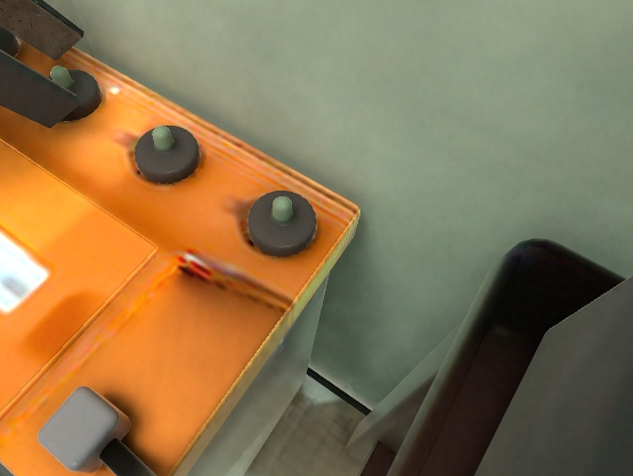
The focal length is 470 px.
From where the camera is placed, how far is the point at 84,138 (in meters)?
0.262

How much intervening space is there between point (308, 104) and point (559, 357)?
15.0 cm

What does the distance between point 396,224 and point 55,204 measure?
0.178 m

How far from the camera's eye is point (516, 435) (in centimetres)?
11.7

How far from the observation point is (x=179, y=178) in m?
0.249

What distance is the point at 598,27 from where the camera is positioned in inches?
5.14

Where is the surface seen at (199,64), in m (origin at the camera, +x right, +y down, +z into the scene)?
(-0.063, -0.093, 0.245)

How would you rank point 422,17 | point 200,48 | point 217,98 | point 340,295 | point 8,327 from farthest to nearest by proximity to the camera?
1. point 340,295
2. point 217,98
3. point 200,48
4. point 8,327
5. point 422,17

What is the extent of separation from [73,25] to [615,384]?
0.980 ft

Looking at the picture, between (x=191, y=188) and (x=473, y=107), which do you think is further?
(x=191, y=188)

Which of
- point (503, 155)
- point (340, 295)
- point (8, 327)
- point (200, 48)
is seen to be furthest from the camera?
point (340, 295)

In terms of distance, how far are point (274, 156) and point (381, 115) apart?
0.293 ft

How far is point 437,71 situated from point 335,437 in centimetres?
48.8

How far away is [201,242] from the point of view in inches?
9.28

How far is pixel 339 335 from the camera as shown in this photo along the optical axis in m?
0.439

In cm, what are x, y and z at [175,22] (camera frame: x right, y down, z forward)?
(-7.2, -10.9, 22.9)

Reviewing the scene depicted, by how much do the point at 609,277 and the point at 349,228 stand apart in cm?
11.8

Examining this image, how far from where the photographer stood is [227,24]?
0.688 ft

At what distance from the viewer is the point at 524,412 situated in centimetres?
12.2

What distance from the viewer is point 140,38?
25.7 cm

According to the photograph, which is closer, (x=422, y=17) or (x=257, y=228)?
(x=422, y=17)

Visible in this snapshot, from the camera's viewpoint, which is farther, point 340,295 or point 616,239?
point 340,295

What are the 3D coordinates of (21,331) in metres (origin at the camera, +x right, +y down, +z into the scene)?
(-0.130, 0.041, 0.203)
